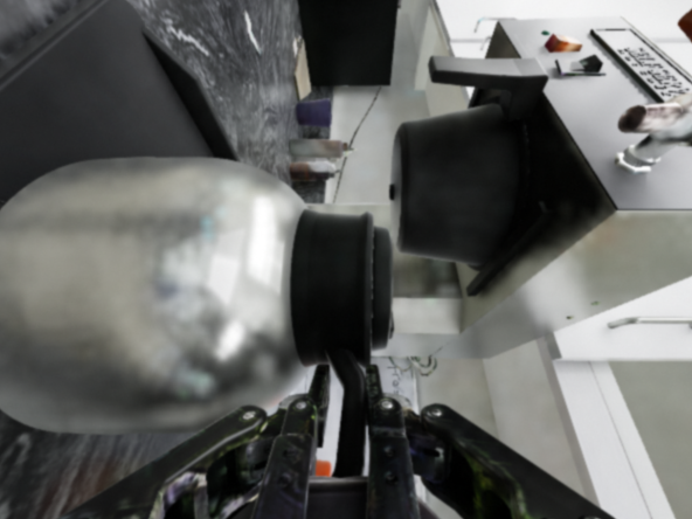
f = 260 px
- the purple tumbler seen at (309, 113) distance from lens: 89.2 centimeters.
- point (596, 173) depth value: 13.3 centimeters.
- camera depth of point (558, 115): 15.9 centimeters.
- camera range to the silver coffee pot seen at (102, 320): 10.1 centimeters.
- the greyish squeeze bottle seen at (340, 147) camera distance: 80.0 centimeters.
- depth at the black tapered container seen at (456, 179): 19.9 centimeters.
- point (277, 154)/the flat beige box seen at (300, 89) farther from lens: The flat beige box seen at (300, 89).
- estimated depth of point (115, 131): 21.9 centimeters.
